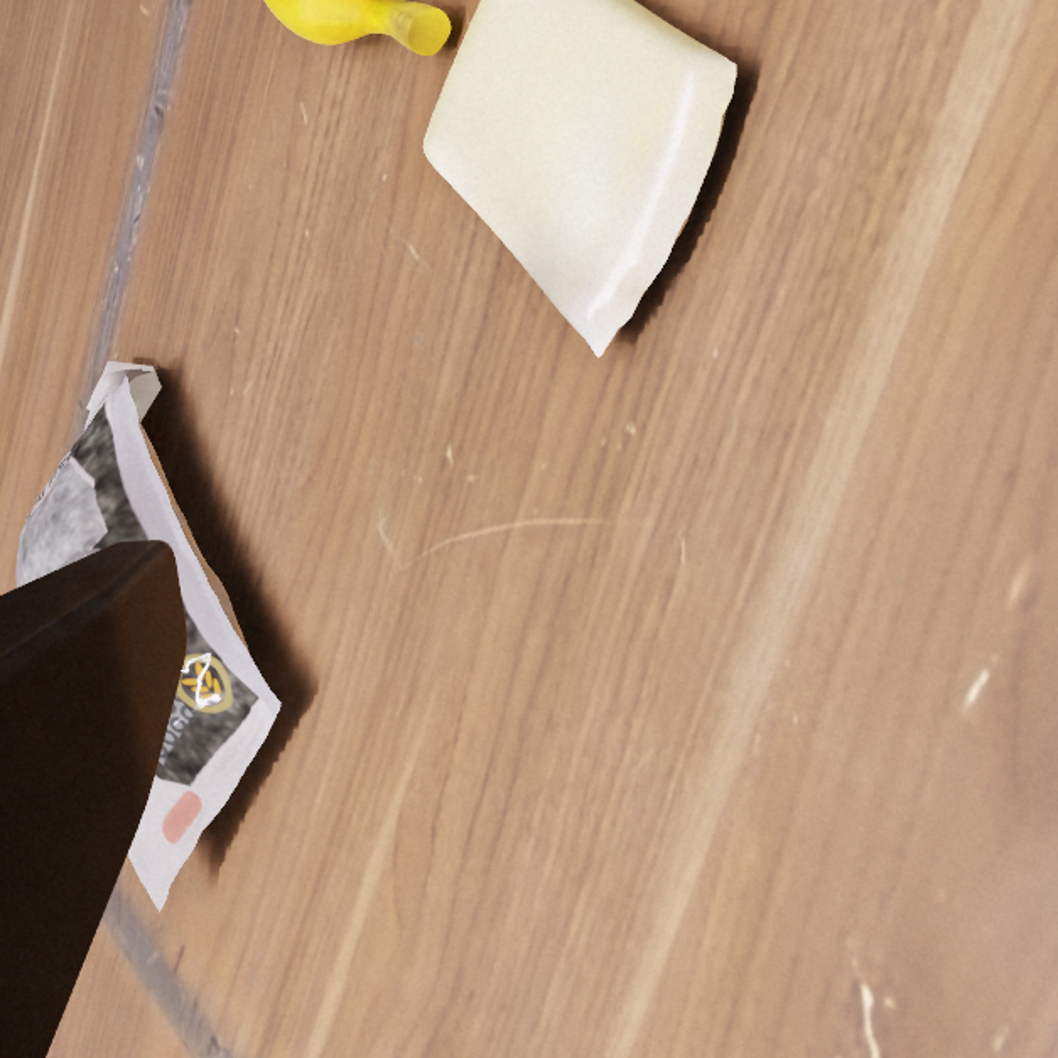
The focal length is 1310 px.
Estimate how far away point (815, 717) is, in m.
0.303
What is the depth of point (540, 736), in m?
0.364
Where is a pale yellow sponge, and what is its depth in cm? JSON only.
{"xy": [584, 86], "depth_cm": 33.7}
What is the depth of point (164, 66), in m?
0.525
